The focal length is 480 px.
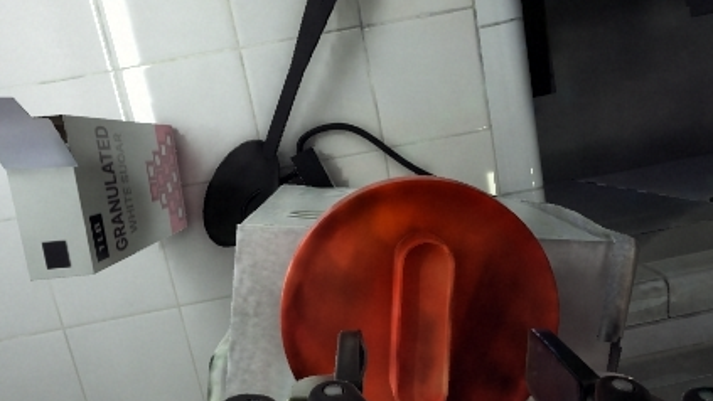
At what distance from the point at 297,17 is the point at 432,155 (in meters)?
0.17

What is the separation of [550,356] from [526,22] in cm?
123.5

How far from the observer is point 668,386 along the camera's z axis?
0.48 metres

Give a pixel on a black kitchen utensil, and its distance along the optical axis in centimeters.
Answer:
[253, 174], 45.0 centimeters

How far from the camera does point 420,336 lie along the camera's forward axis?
19.2 centimetres

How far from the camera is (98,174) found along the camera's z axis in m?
0.31

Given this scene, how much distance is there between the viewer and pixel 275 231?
26.0cm

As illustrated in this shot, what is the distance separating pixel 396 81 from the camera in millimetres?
445

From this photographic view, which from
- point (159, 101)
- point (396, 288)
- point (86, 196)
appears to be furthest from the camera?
point (159, 101)

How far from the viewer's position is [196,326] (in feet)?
1.54

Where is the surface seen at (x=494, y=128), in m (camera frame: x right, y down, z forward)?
(0.131, -0.067, 0.451)

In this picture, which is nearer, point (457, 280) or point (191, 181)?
point (457, 280)

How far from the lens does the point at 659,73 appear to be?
1.36 metres

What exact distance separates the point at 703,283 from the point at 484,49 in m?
0.33

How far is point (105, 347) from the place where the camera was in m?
0.47

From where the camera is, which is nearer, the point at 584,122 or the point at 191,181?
the point at 191,181

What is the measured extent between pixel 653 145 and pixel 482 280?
57.04 inches

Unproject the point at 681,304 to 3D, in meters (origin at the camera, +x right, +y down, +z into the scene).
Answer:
(0.337, 0.107, 0.477)
